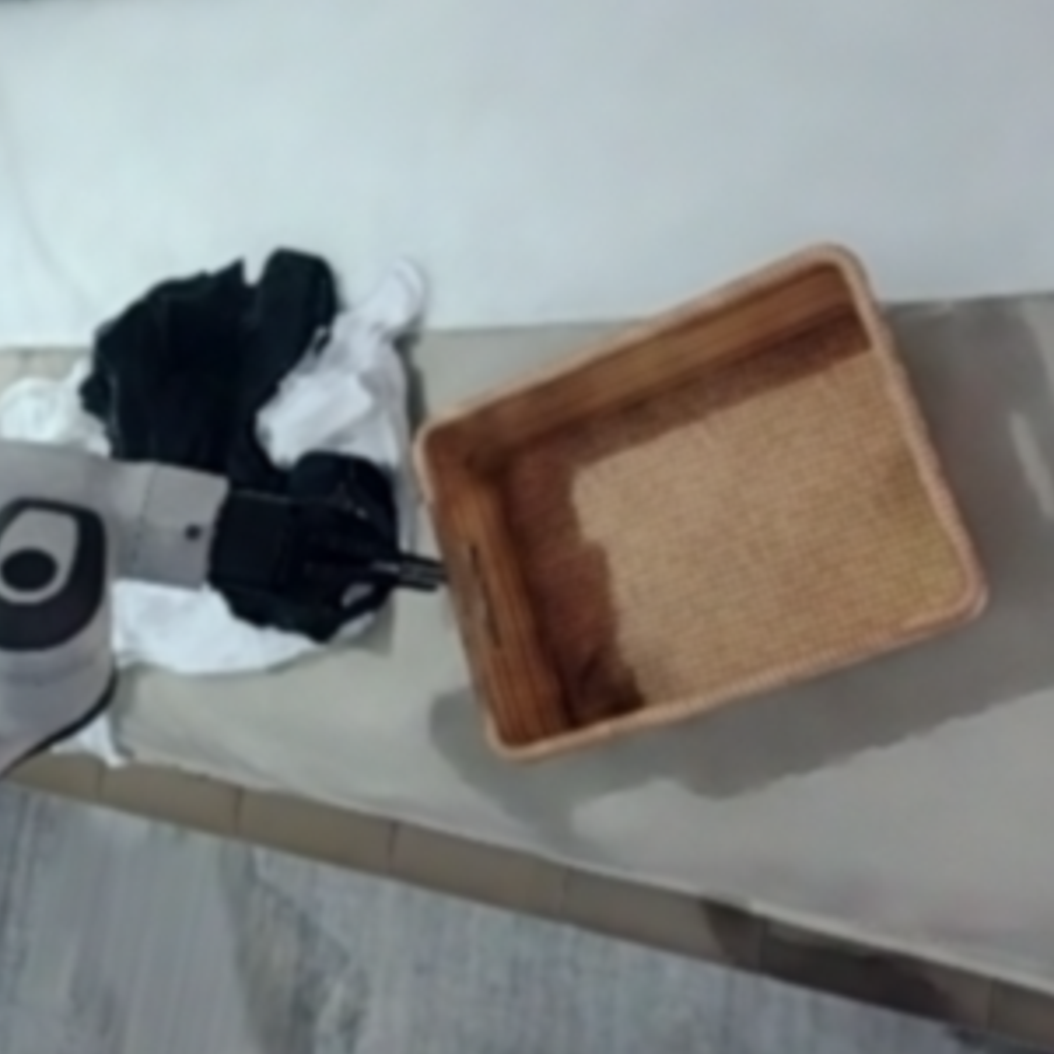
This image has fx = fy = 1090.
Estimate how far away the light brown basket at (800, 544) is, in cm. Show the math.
Actual size ≈ 39.6 cm
Opposite edges: (451, 603), (920, 421)
Size in pixels = sqrt((920 - 451)^2 + (603 - 421)^2) = 503 px
Distance from the camera = focal length * actual size / size in pixels = 1090 * 39.6 / 503 = 85.8 cm
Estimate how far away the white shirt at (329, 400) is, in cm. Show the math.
Actual size ≈ 13.5 cm
Opposite edges: (270, 400), (405, 402)
Size in pixels = sqrt((405 - 270)^2 + (402 - 400)^2) = 135 px
Distance from the camera = focal length * actual size / size in pixels = 1090 * 13.5 / 135 = 109.0 cm
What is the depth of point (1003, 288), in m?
0.894
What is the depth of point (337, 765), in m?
1.101
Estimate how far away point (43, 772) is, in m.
1.450
